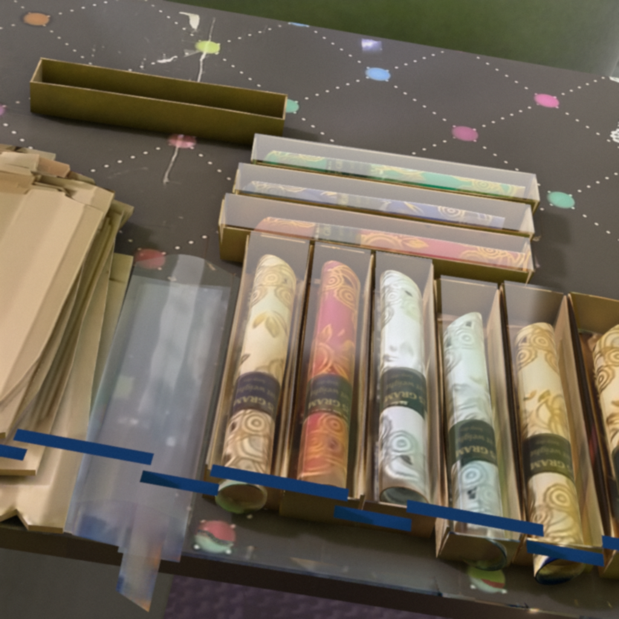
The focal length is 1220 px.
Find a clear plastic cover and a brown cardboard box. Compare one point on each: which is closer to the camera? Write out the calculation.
Clear plastic cover: at (173, 343), depth ≈ 46.8 cm
Brown cardboard box: at (77, 98), depth ≈ 59.2 cm
Comparison: 46.8 < 59.2
Closer: clear plastic cover
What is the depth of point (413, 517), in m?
0.42
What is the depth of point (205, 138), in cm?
60.3
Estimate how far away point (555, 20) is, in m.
0.83
